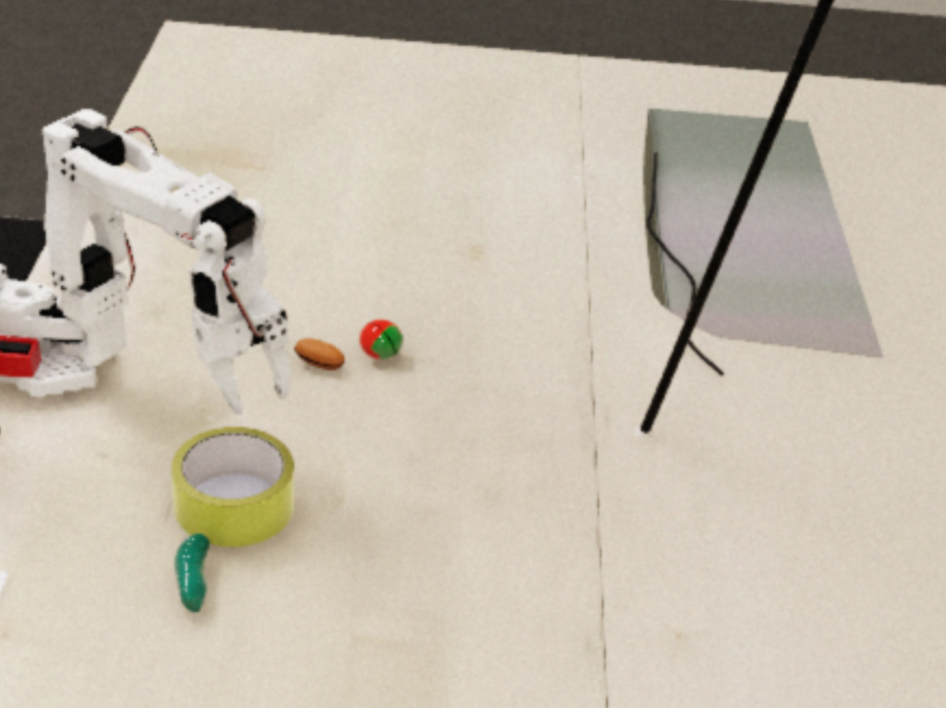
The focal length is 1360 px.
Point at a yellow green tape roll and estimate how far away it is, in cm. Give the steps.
Position in the image: (251, 473)
Opposite edges: (172, 486), (293, 486)
Apparent span = 293 − 172 = 121 px
Actual span ≈ 9.6 cm
Depth = focal length × actual span ÷ apparent span = 1360 × 9.6 ÷ 121 = 107.9 cm
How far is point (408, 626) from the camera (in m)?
1.030
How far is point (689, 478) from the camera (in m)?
1.178
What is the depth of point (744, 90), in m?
1.777
